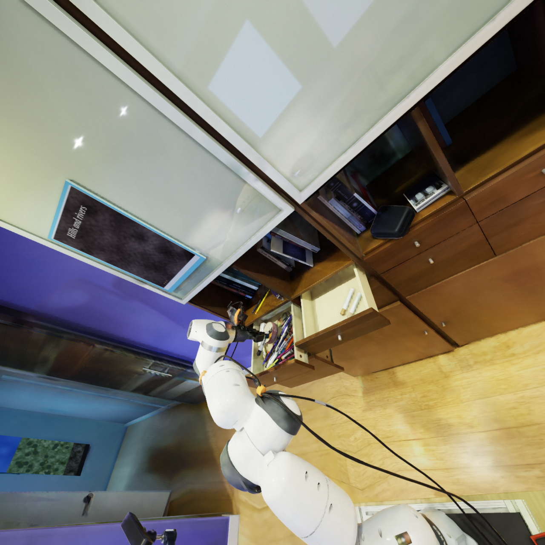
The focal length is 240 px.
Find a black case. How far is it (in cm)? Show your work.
Position in the image: (387, 224)
Edges: (373, 221), (411, 222)
Apparent size = √((411 − 373)² + (222 − 221)²) = 38 px
True size ≈ 12.7 cm
Distance from the camera = focal length × true size / apparent size = 240 × 12.7 / 38 = 80.2 cm
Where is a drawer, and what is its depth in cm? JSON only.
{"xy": [451, 221], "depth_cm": 79.2}
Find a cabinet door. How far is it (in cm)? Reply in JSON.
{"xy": [449, 302], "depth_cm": 111.9}
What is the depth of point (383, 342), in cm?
140.2
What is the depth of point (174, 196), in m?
0.73
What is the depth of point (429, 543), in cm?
44.8
